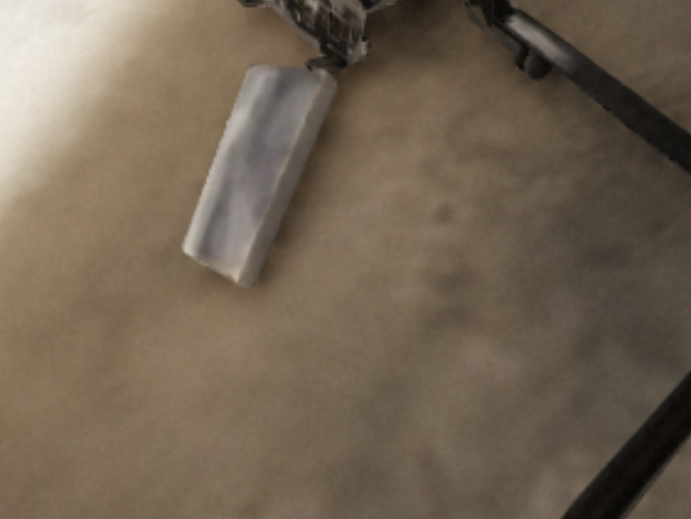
depth order the surface at (601,97) vs the tapered grey metal slab at (244,239) - farther:
tapered grey metal slab at (244,239)
range to the surface at (657,458) (metres):
0.107
est. distance the tapered grey metal slab at (244,239) to the surface at (281,75) (metres):
0.106
the surface at (281,75) vs the surface at (539,65) farther:
surface at (281,75)
the surface at (281,3) z distance from camera (metres):
0.567
